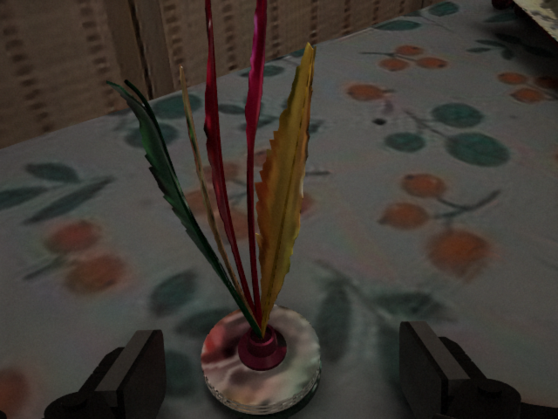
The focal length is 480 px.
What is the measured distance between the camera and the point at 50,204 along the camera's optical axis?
9.82 inches

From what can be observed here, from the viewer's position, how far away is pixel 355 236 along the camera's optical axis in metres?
0.224

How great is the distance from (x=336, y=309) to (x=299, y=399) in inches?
1.81

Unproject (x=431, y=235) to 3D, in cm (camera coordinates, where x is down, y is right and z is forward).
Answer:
(1.2, 7.0, 22.3)

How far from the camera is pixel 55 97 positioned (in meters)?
0.420

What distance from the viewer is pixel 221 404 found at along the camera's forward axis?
162 millimetres

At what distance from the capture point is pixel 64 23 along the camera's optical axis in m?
0.402

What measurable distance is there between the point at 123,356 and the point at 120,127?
21.1 centimetres

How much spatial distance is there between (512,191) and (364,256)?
0.301 feet

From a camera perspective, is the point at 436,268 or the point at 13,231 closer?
the point at 436,268

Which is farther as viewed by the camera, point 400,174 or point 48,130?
point 48,130

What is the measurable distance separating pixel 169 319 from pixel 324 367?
0.208 ft

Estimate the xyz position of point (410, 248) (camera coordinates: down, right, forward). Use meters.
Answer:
(0.017, 0.059, 0.217)

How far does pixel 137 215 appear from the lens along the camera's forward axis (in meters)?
0.241

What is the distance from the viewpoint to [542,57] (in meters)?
0.373

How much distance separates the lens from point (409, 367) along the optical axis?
5.44 inches

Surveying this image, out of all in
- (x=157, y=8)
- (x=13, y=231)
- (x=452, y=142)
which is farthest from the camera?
(x=157, y=8)
